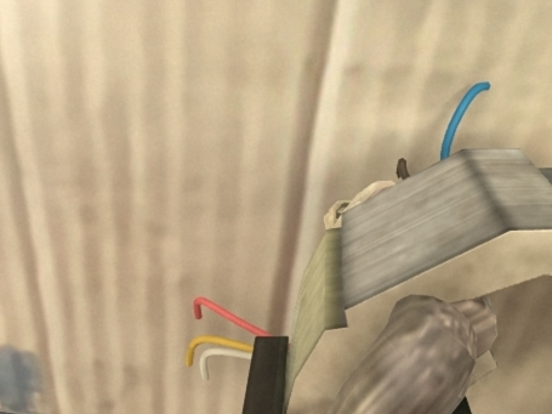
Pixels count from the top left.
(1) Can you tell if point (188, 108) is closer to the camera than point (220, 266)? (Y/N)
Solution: Y
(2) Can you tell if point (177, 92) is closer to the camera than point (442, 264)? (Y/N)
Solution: N
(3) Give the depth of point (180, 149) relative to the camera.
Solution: 0.141 m
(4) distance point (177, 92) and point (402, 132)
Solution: 0.057 m
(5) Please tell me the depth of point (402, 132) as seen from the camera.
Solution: 0.132 m
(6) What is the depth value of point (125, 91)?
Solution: 0.135 m
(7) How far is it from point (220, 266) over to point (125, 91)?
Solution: 0.056 m
